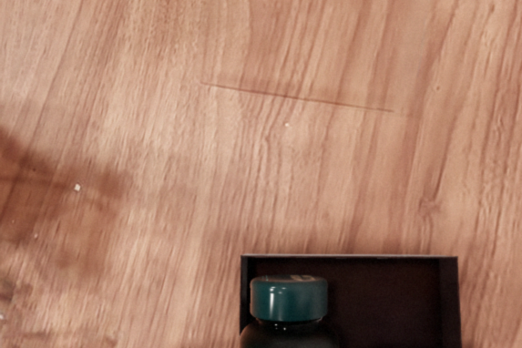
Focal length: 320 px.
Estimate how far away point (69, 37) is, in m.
0.220
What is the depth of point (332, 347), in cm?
14.5
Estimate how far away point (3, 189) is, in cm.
20.8
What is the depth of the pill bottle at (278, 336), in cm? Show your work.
Physical size ≈ 4.6 cm
Edges: (239, 336), (337, 336)
Apparent size = 337 - 239 = 98 px
Depth = focal length · physical size / apparent size = 320 · 4.6 / 98 = 15.0 cm
